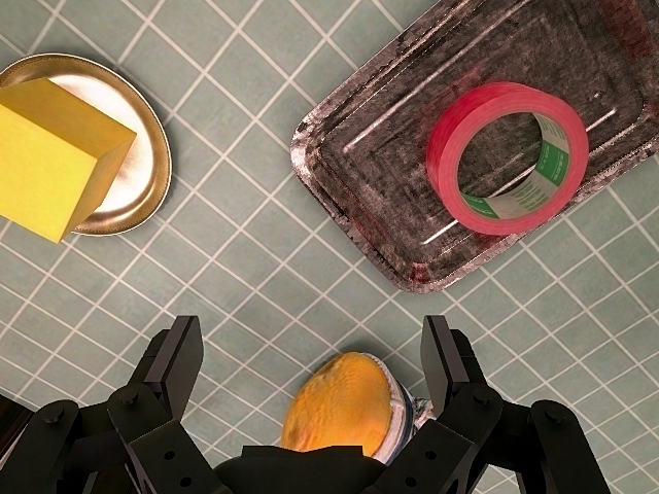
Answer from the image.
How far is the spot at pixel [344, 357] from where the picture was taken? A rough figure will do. That's 41 cm.
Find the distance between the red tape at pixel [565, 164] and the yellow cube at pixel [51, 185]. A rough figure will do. Straight line: 34 cm.
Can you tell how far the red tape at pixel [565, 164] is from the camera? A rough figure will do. About 31 cm from the camera.
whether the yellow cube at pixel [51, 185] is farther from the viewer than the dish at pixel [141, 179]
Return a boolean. False
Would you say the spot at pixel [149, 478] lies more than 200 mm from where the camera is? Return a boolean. False
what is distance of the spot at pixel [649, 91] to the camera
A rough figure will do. 33 cm from the camera.
